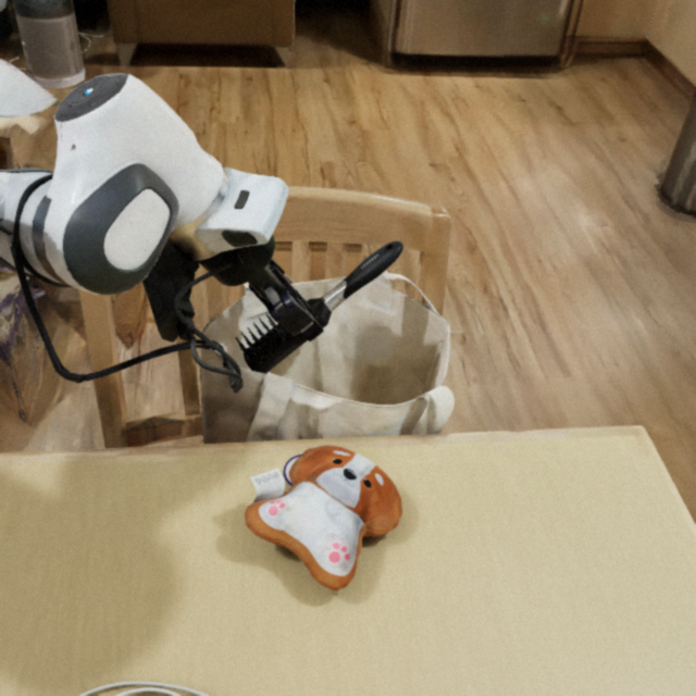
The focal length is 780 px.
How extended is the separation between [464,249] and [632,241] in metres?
0.571

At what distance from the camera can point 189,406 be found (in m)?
1.125

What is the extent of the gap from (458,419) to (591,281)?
763mm

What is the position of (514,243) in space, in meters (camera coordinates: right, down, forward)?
(0.536, -0.337, 2.502)

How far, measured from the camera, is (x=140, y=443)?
3.708ft

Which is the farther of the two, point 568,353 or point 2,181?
point 568,353

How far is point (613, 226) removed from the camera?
2614mm

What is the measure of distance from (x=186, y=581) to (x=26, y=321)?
1.291 metres

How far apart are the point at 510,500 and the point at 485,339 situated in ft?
4.572

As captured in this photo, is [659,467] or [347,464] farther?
[659,467]

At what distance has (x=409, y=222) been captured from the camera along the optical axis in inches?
38.54

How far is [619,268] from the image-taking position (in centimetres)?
243.3

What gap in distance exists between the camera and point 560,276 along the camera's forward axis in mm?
2379

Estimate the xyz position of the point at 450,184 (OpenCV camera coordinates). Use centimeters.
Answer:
(36.4, -57.9, 275.8)

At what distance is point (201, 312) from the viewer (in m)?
2.146

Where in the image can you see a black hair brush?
[383, 259]

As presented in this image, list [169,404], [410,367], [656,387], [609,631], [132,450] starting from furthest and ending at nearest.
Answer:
[656,387], [169,404], [410,367], [132,450], [609,631]

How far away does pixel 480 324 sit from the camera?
2182mm
